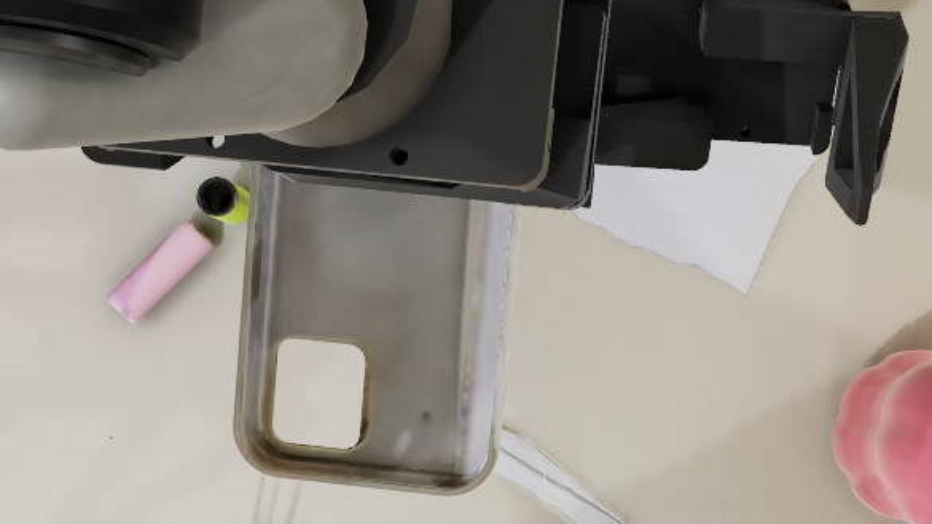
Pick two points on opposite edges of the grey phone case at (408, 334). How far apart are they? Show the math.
Real size ≈ 7.4 cm
Endpoints: (240, 319), (509, 344)
Size in the image = √((509 − 240)² + (344 − 319)²) = 270 px
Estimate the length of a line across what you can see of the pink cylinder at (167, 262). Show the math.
Real size ≈ 5.1 cm
Endpoints: (118, 311), (201, 231)
Size in the image = √((201 − 118)² + (311 − 231)²) = 115 px
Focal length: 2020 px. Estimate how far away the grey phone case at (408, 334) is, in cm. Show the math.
Distance = focal length × real size ÷ size in the image = 2020 × 7.4 ÷ 270 = 55.4 cm
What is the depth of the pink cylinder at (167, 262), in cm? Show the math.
Distance = focal length × real size ÷ size in the image = 2020 × 5.1 ÷ 115 = 89.6 cm
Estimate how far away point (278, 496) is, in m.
0.916
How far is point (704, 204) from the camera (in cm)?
93.3
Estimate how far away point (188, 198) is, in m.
0.931
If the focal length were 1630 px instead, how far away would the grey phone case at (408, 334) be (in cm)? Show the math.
Distance = focal length × real size ÷ size in the image = 1630 × 7.4 ÷ 270 = 44.7 cm
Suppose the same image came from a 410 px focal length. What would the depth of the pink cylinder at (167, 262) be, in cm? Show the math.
Distance = focal length × real size ÷ size in the image = 410 × 5.1 ÷ 115 = 18.2 cm
